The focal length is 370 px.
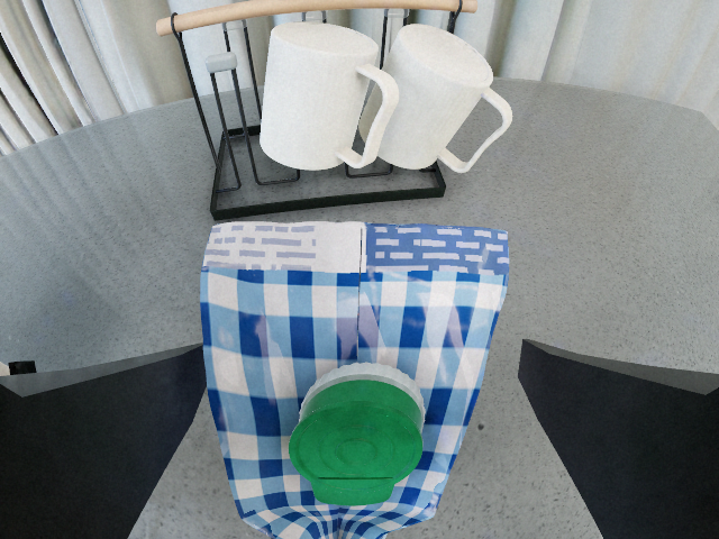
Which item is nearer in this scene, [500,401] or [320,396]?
[320,396]

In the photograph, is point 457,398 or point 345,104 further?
point 345,104

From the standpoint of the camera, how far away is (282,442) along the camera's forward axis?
0.08 metres

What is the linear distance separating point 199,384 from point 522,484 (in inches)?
9.68

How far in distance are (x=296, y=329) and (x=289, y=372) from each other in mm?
10

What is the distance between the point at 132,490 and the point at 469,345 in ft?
0.26

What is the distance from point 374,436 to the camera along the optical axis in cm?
7.4

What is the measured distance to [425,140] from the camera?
0.28 meters

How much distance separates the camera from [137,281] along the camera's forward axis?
0.30m

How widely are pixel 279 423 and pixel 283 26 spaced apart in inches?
10.73

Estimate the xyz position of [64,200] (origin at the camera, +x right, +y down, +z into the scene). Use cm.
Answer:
(-36.6, -8.6, 35.7)

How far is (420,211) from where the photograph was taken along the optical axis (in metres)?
0.35

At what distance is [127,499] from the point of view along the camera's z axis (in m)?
0.05

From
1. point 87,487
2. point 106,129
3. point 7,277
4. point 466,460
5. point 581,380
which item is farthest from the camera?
point 106,129

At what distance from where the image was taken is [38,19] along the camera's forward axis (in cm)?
28.1

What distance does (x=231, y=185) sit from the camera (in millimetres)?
362

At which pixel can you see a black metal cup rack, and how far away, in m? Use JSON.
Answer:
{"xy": [209, 16], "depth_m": 0.218}

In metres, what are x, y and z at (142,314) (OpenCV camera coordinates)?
(-0.189, 0.040, 0.285)
